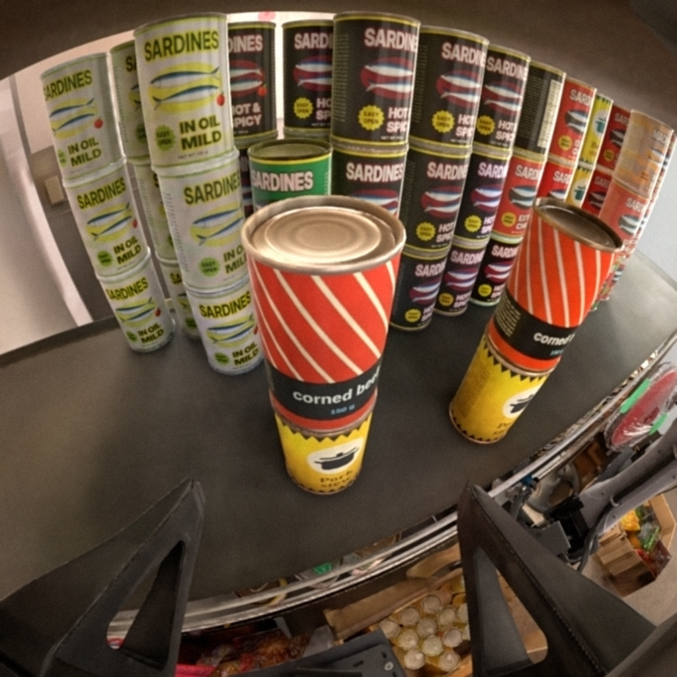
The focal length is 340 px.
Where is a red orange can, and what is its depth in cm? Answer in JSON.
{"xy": [342, 289], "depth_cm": 9.4}
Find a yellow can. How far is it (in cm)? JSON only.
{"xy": [321, 470], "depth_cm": 18.1}
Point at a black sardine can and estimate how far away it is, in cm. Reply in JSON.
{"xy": [379, 90], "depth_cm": 15.8}
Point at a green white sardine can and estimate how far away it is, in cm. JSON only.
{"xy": [175, 61], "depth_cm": 11.4}
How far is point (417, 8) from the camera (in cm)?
16.9
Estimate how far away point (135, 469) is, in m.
0.212
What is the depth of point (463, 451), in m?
0.236
